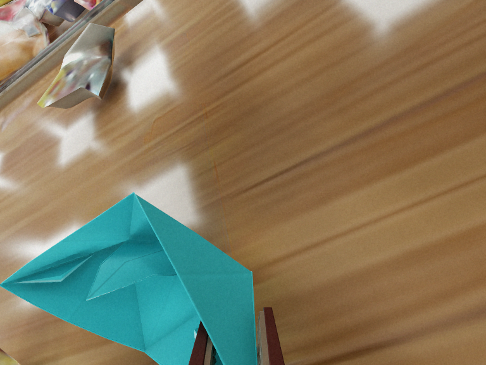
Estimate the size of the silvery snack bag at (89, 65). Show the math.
True size ≈ 14.9 cm
Endpoints: (65, 108), (112, 27)
Apparent size = √((112 - 65)² + (108 - 27)²) = 94 px
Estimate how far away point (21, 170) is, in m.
0.409
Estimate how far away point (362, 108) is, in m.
0.199
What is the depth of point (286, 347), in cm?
15.9
